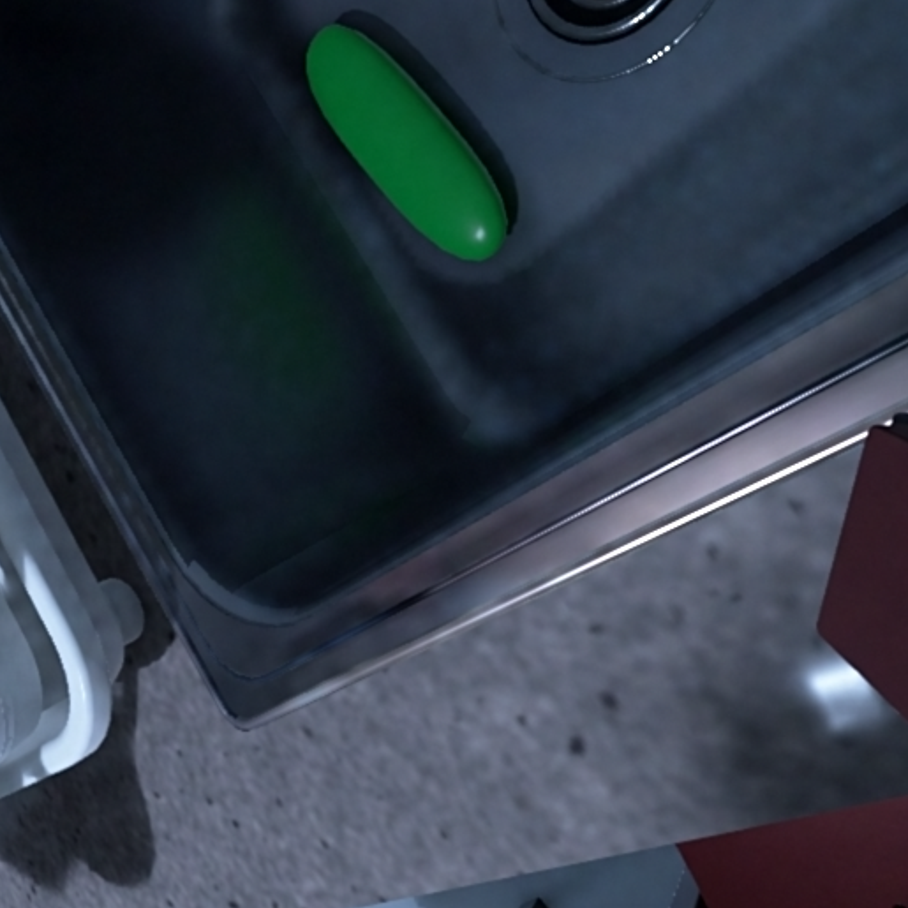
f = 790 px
the green capsule near column 443, row 186 width estimate (cm)	4.6
max dimension of the green capsule near column 443, row 186 (cm)	14.9
the green capsule near column 443, row 186 distance from lens (cm)	38.2
